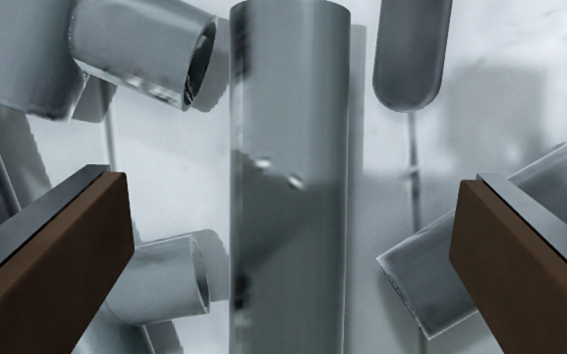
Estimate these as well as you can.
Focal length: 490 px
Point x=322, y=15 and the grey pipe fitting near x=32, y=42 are 7.3 cm apart.
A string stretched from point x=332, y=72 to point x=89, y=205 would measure 7.5 cm.
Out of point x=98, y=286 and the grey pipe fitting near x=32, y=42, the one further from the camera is the grey pipe fitting near x=32, y=42.
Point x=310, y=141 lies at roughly 12.1 cm from the camera.
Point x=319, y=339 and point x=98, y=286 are 7.2 cm apart.
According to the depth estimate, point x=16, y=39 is 12.4 cm from the camera.
